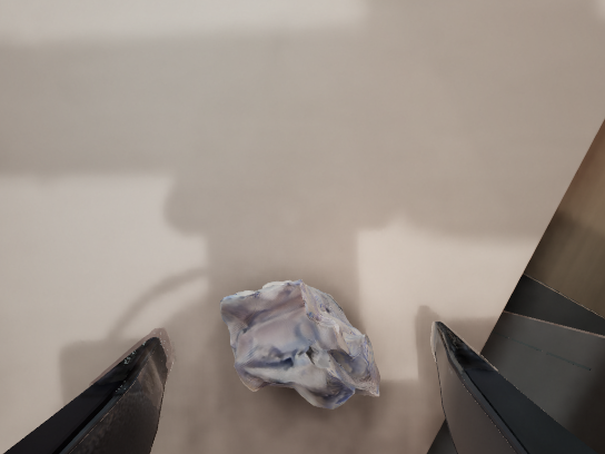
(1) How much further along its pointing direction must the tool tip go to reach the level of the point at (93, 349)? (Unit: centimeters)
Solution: 1.2 centimeters
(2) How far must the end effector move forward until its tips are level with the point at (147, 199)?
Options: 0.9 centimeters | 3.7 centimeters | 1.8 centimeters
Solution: 3.7 centimeters
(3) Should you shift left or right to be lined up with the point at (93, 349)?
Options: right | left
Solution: left
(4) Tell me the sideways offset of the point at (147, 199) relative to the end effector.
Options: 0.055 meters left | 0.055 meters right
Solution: 0.055 meters left
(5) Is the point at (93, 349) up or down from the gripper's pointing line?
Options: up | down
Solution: down
